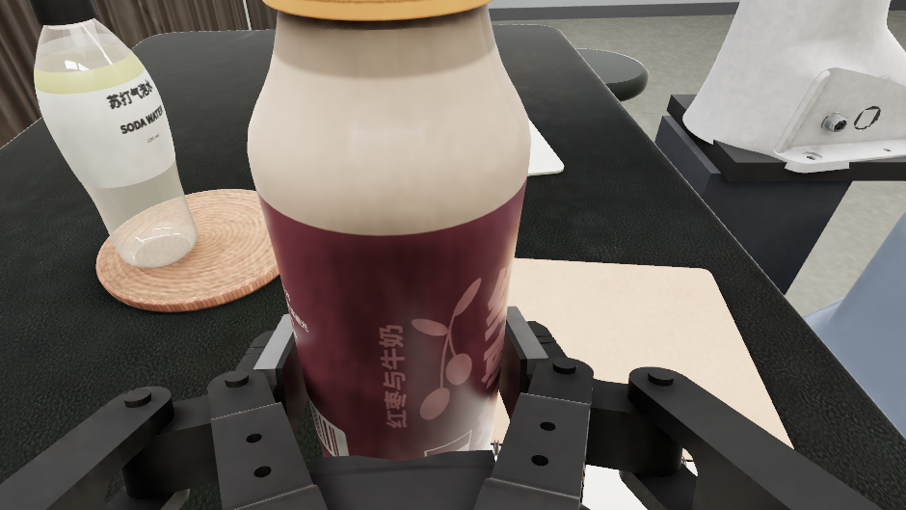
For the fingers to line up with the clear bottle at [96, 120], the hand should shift 17.8 cm left.
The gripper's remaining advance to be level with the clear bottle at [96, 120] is 18.3 cm.
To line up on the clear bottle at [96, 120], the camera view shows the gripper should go up.
